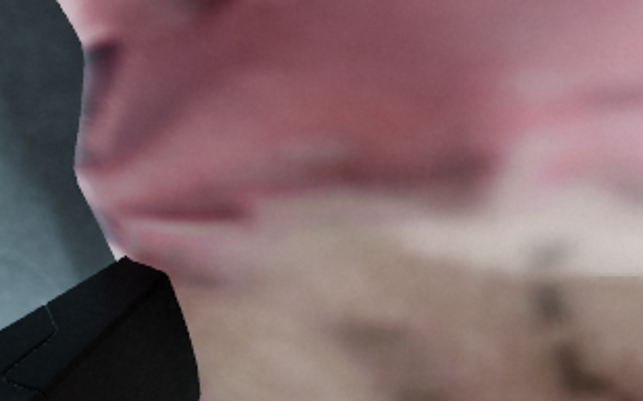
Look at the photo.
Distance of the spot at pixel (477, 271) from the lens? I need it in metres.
0.053 m.
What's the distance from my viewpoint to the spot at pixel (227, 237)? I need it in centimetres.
6.7 cm.
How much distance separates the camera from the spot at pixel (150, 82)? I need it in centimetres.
6.8 cm.
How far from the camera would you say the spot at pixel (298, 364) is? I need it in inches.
3.0 in.
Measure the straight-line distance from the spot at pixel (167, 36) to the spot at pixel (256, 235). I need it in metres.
0.021 m.
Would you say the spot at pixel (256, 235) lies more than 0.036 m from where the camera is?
Yes.
